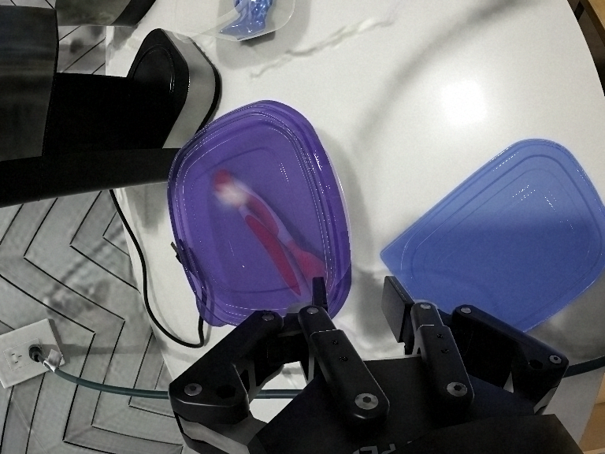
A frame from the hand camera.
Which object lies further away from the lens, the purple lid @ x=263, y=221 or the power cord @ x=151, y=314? The power cord.
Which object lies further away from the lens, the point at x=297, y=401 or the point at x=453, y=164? The point at x=453, y=164.
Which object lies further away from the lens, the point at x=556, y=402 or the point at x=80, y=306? The point at x=80, y=306.
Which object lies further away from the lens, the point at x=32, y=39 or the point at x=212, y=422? The point at x=32, y=39.
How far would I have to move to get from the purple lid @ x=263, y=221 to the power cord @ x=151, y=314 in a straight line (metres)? 0.334 m.
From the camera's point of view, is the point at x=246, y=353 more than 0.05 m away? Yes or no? Yes.
